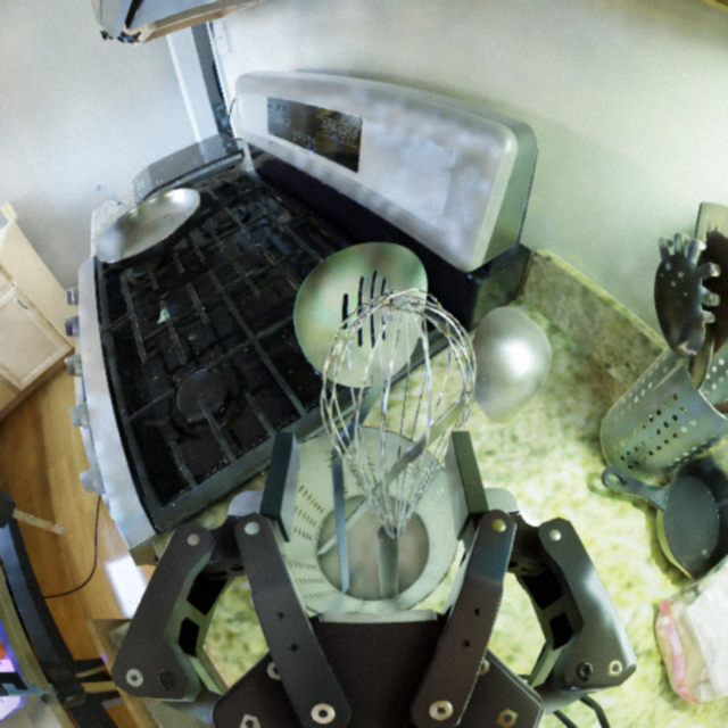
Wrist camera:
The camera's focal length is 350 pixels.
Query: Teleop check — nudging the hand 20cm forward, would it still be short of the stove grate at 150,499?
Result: No.
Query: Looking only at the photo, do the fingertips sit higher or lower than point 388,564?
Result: Higher.
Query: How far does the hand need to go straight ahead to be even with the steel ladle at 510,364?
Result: 5.0cm.
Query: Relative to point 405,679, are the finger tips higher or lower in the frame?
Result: Higher.
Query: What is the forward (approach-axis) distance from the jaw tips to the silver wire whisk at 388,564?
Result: 1.7cm.
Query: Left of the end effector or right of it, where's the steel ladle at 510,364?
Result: Right.
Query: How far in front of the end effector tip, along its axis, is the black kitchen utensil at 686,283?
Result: 9.3cm.
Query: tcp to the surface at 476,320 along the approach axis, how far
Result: 32.5cm.
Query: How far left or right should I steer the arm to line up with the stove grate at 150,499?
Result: Left: 26.1cm.
